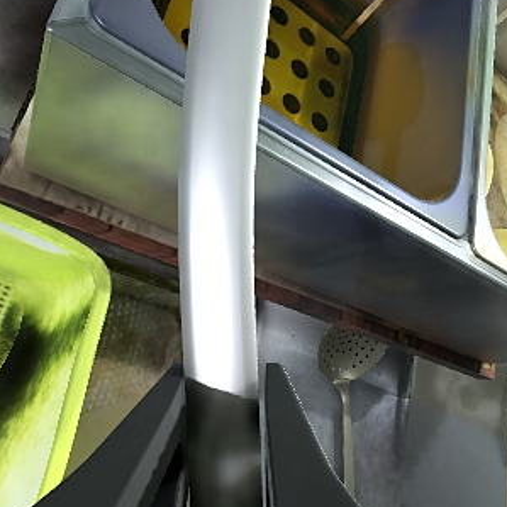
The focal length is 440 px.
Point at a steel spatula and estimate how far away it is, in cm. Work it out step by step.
Pixel: (211, 297)
Opposite edges: (179, 285), (253, 286)
Size in pixels = sqrt((253 - 179)^2 + (286 - 285)^2) = 74 px
True size ≈ 1.4 cm
Depth = focal length * true size / size in pixels = 440 * 1.4 / 74 = 8.3 cm
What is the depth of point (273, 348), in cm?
54.8
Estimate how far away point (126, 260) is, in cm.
46.8
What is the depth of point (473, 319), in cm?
42.5
